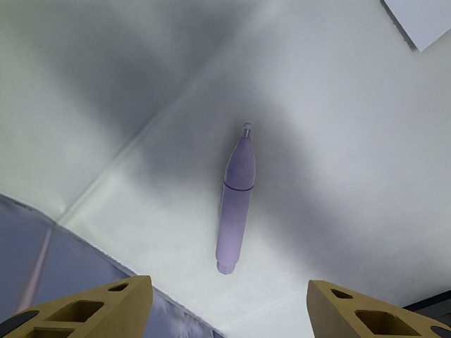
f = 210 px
> How far forward is pixel column 197, row 78, measured from the fingertips along where the gripper points?
Around 3.3 inches to go.
> The light purple tapered cylinder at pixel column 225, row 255 within 2 inches of the fingers' ends?
Nope
> How far is pixel column 401, row 77 in front of your fingers, counting only the gripper's forward direction?
3.2 inches ahead.
> am I lined up on pixel column 197, row 78 to within 2 inches
Nope
> To aim at pixel column 401, row 77, where should the TCP go, across and up or down?
You'd go 4.2 inches right and 3.4 inches up.
> Please estimate how far pixel column 417, row 167 lies ahead of the gripper tips along its pointing axis.
I'd say 3.5 inches.
> Left or right: which way must the jaws travel to line up with pixel column 417, row 167?
Confirmed: right.
